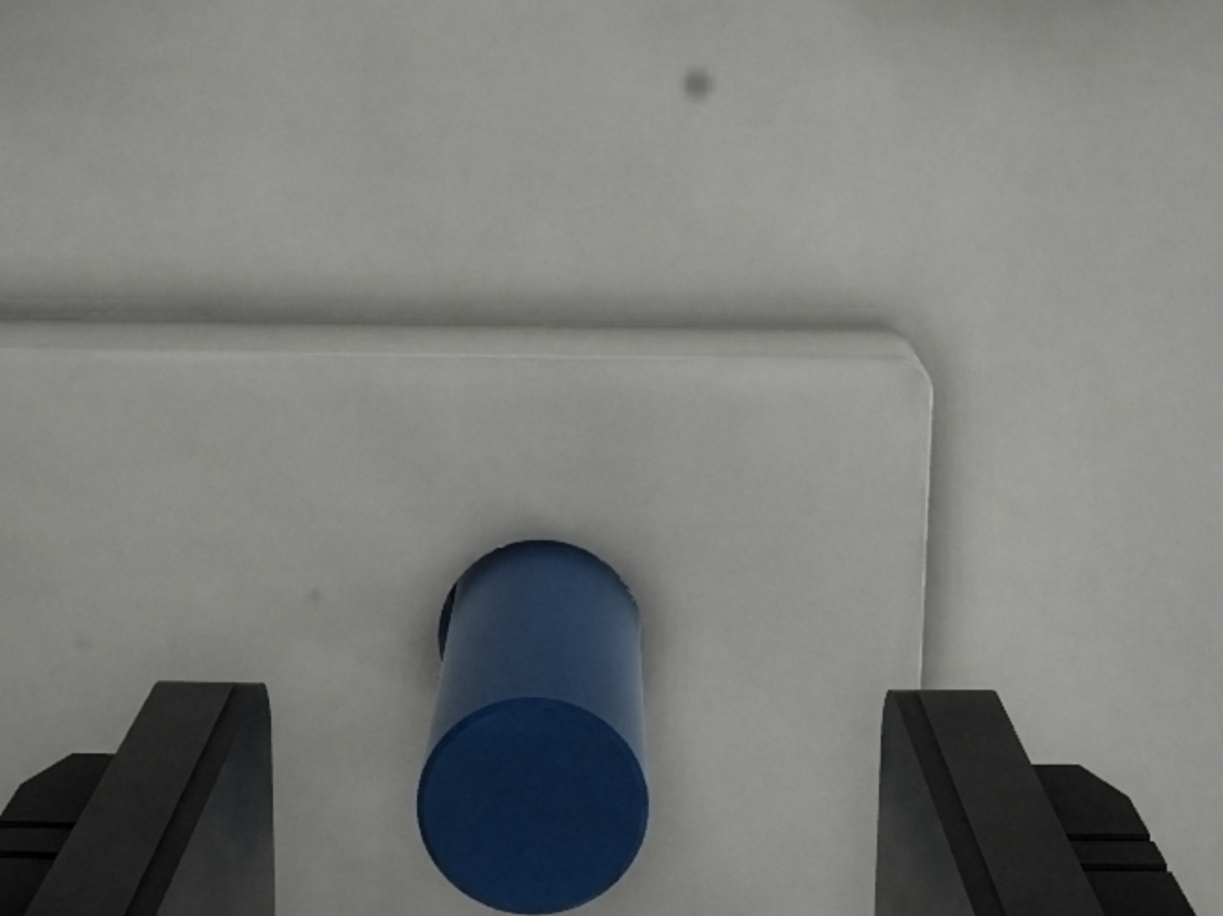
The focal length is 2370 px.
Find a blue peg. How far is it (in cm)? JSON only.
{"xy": [524, 679], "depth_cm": 16.5}
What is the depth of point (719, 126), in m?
0.203
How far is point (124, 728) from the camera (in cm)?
19.9
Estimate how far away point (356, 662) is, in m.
0.198
